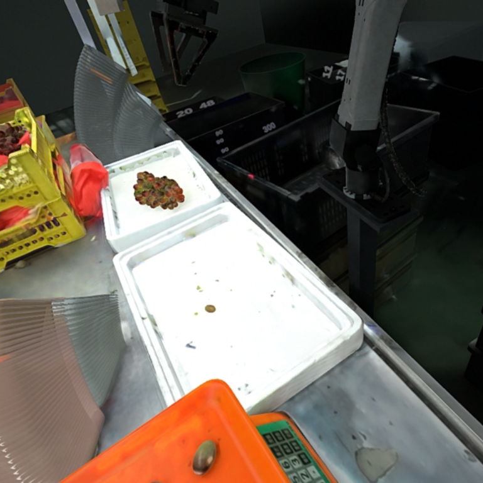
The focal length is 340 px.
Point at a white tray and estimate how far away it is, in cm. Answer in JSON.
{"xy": [288, 327], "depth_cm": 56.2}
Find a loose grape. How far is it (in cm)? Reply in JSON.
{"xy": [209, 451], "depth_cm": 33.5}
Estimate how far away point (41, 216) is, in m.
0.859
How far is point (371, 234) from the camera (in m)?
0.723
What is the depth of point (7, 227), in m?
0.842
